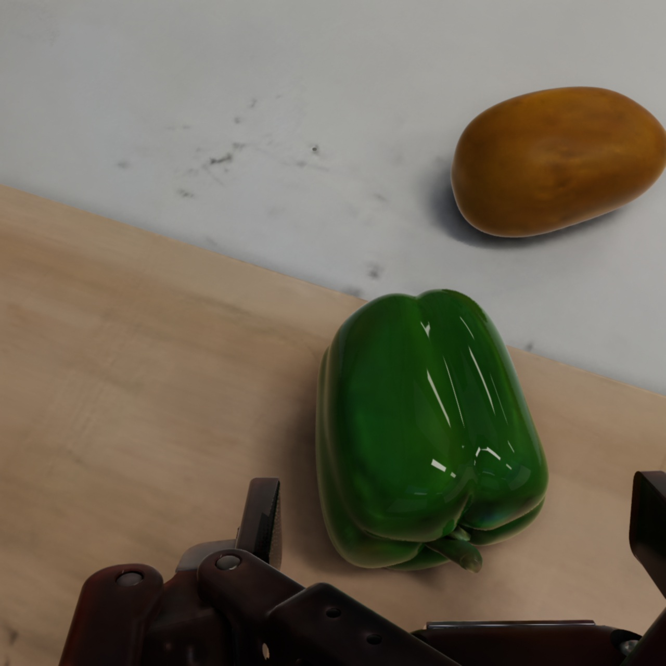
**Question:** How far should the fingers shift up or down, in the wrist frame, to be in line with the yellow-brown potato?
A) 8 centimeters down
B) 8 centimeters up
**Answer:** B)

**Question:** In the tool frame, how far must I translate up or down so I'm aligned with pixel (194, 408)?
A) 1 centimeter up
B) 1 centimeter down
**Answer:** B)

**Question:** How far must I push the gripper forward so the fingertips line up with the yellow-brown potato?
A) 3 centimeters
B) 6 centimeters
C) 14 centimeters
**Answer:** C)

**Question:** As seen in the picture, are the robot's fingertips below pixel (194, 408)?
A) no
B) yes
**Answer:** B)

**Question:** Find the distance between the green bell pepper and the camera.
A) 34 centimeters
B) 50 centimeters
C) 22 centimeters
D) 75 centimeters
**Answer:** C)

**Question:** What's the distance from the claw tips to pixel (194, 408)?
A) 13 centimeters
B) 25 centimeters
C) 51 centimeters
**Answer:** A)

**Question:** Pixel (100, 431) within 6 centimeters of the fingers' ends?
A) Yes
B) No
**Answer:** B)

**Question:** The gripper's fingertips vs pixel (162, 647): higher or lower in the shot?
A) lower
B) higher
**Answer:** B)

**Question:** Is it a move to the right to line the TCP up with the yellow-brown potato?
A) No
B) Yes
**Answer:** B)

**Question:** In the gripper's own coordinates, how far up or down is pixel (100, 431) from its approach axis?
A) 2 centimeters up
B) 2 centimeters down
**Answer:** B)

